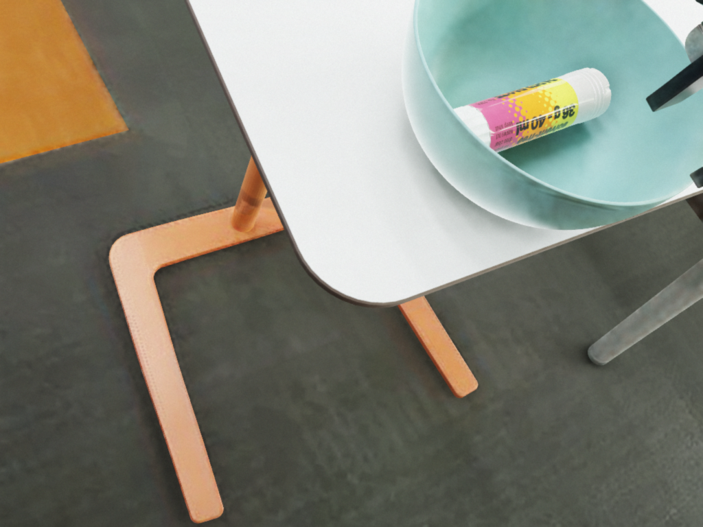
> Is the gap between the camera and pixel (596, 57) smaller than 20 centimetres?
No.
> For pixel (354, 333) and pixel (329, 239), how much farther from the camera is the first? Roughly is fine. Spell it out.
Sixty-eight centimetres.
> how far is it pixel (81, 390) to pixel (393, 217)
Roughly is fine. Spell it out.
Sixty-six centimetres.
> Looking at this photo, what's the depth of pixel (81, 390)? Roughly is fine. Spell it out.
Eighty-nine centimetres.
> Can you tell if pixel (24, 324) is closer to the camera than pixel (393, 217)?
No.
